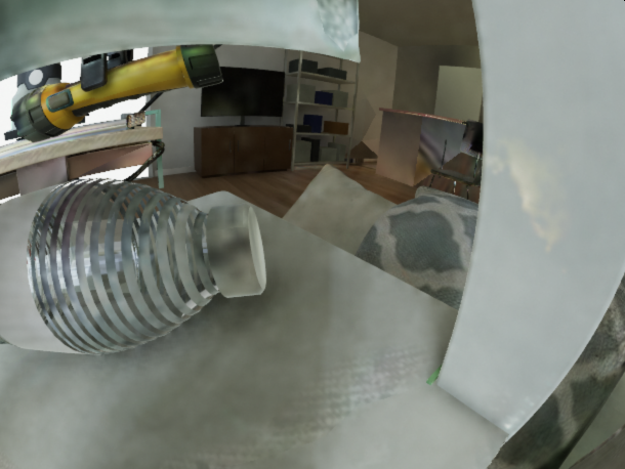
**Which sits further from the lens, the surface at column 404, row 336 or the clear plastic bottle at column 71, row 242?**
surface at column 404, row 336

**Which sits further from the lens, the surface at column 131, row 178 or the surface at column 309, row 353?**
surface at column 131, row 178

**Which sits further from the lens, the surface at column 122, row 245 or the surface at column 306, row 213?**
surface at column 306, row 213

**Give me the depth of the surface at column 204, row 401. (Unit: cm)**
6.7

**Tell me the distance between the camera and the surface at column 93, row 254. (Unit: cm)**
6.3

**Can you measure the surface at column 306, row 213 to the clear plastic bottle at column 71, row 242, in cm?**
46.6

